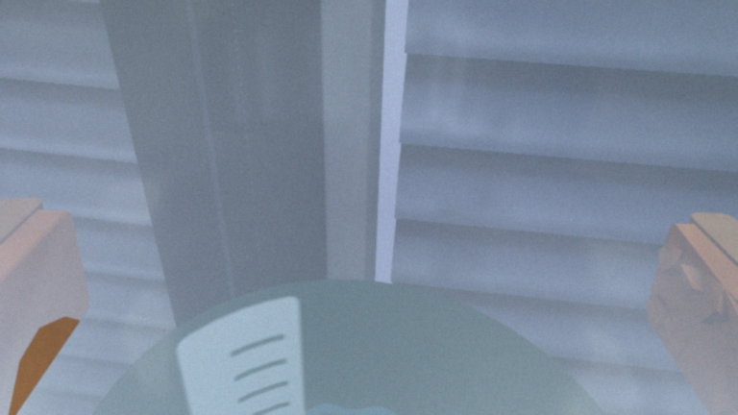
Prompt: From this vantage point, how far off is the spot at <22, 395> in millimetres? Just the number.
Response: 56

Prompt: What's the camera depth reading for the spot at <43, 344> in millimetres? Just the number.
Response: 59

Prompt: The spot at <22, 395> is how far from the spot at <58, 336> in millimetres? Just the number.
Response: 7

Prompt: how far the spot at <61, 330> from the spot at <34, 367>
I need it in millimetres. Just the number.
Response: 6

